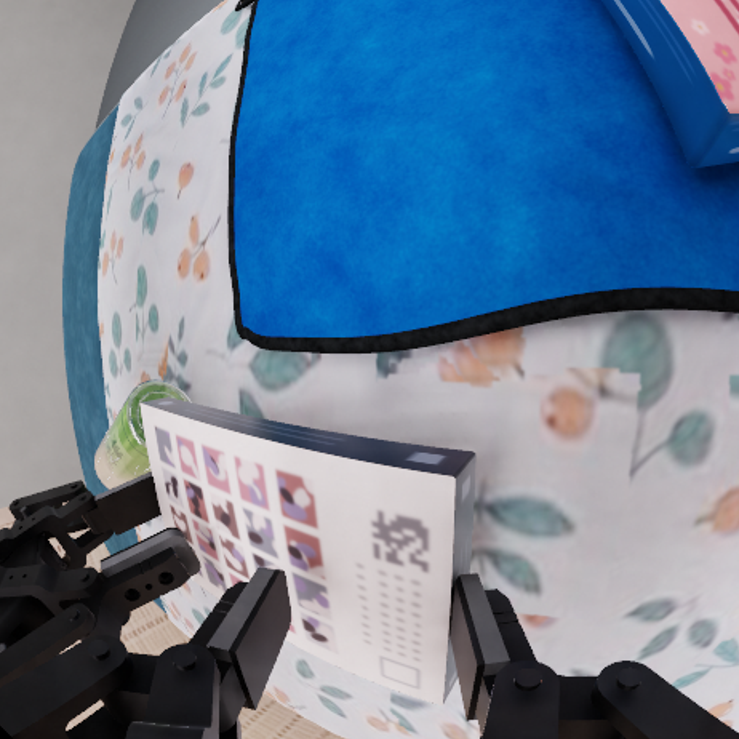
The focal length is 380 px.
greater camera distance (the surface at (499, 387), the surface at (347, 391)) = the surface at (347, 391)
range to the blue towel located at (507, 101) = 12 centimeters
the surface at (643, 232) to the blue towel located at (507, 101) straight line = 8 centimeters
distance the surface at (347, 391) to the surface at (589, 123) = 16 centimeters
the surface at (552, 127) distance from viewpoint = 11 centimeters
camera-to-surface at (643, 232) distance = 10 centimeters
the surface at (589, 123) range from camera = 10 centimeters
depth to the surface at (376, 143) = 15 centimeters
